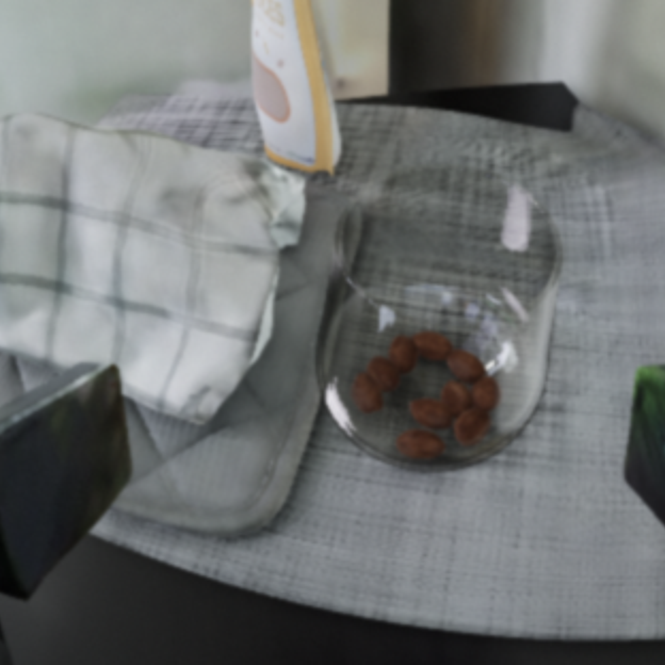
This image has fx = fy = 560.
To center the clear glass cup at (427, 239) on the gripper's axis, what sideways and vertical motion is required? right 1.8 cm, up 1.8 cm
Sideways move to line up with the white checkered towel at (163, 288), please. left 9.4 cm
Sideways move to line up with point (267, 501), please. left 4.7 cm
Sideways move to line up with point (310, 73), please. left 4.0 cm
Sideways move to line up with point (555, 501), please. right 7.3 cm
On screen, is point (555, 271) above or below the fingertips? above
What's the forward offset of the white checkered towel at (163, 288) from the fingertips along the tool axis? 13.0 cm
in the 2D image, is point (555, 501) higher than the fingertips no
